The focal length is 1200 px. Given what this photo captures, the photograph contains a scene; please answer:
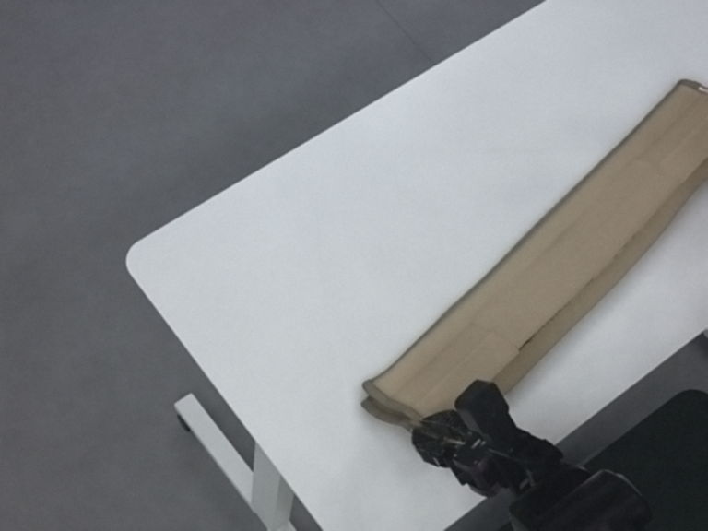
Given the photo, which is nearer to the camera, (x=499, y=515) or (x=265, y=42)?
(x=499, y=515)

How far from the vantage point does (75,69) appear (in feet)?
9.428

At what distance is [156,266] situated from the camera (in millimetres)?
1755

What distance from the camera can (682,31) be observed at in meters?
2.053

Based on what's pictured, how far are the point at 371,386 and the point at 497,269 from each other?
27.6 cm

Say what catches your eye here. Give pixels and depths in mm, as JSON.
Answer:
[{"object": "brown towel", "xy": [541, 269], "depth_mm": 1789}]

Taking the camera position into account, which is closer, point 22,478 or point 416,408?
point 416,408

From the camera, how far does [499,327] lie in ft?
5.641

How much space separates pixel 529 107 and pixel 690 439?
0.712 m

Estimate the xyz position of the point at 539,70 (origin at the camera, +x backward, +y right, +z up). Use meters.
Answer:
(-1.986, 0.306, 0.321)

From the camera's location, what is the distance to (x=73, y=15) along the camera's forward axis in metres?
2.949

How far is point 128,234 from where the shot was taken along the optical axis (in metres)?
2.676

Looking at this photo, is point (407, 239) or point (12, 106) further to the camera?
point (12, 106)

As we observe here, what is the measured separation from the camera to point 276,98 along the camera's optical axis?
113.37 inches

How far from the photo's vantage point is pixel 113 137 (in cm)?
279.2

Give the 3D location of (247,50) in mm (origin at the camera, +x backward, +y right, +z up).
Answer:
(-2940, -260, 525)

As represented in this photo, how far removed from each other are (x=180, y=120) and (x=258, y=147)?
19.7cm

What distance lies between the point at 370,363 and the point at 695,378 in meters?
1.157
